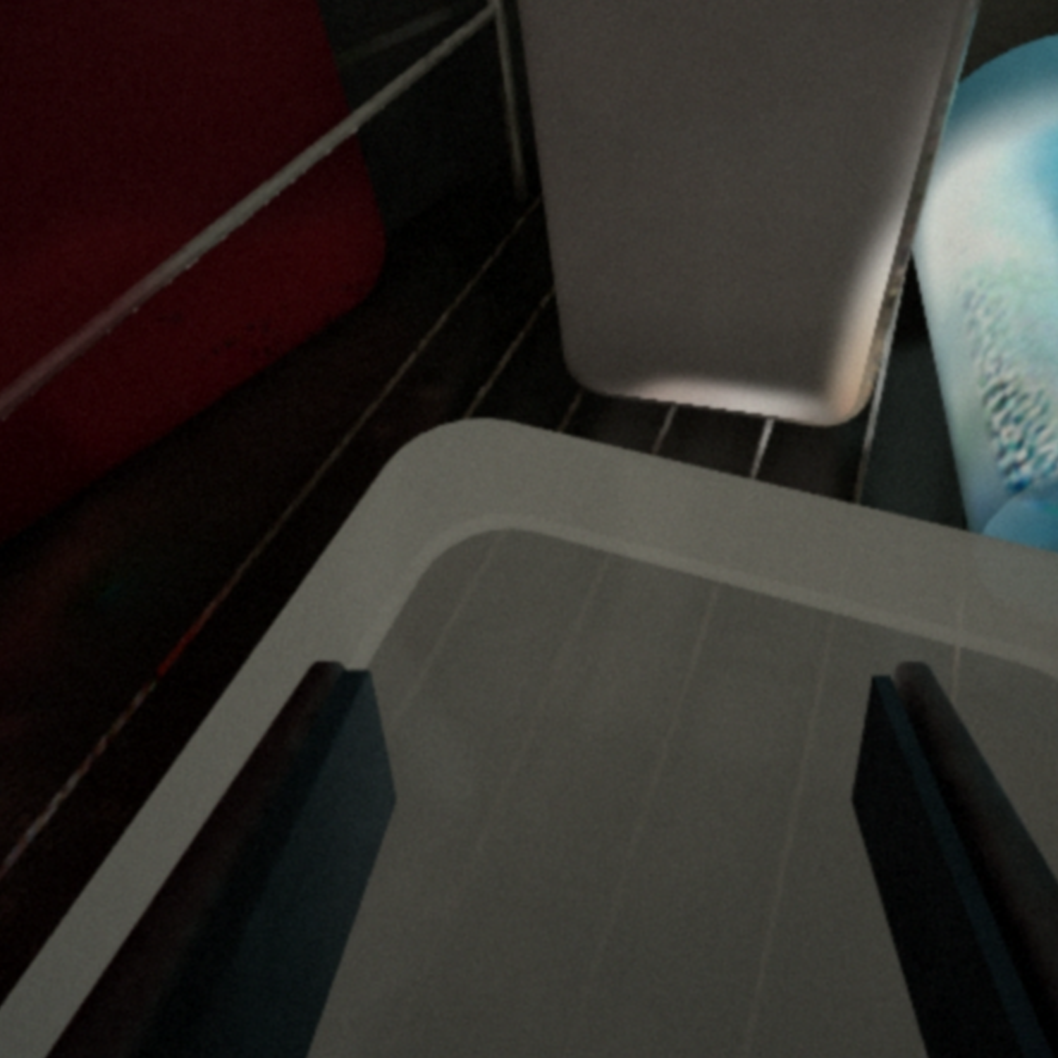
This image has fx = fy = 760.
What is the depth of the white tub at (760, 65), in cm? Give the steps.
Physical span ≈ 8.8 cm
Opposite edges: (530, 106), (950, 110)
Span in pixels = √((950 − 530)² + (110 − 106)²) = 420 px
Distance = focal length × physical span / span in pixels = 760 × 8.8 / 420 = 15.9 cm
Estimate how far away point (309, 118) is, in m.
0.23
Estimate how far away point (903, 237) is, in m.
0.17
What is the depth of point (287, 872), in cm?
6.6
